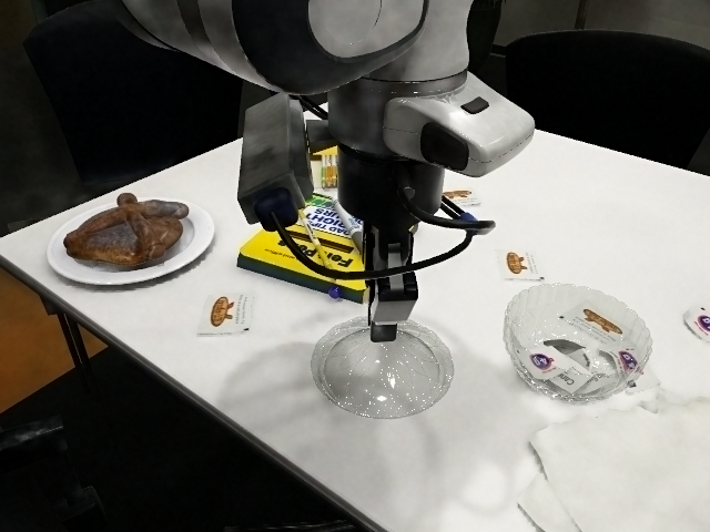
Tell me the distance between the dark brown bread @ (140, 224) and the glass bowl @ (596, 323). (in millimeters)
Around 493 mm.
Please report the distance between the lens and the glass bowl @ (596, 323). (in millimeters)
The depth is 570 mm.
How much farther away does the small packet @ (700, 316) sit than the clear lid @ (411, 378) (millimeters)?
by 114 mm
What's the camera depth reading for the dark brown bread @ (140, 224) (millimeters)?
Roughly 673 mm from the viewpoint.
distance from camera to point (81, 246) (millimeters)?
Approximately 675 mm.
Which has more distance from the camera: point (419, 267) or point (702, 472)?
It's point (702, 472).
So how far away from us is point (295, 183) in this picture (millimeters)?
It's 334 mm away.
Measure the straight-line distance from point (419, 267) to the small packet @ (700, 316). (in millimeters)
Roughly 398 mm.
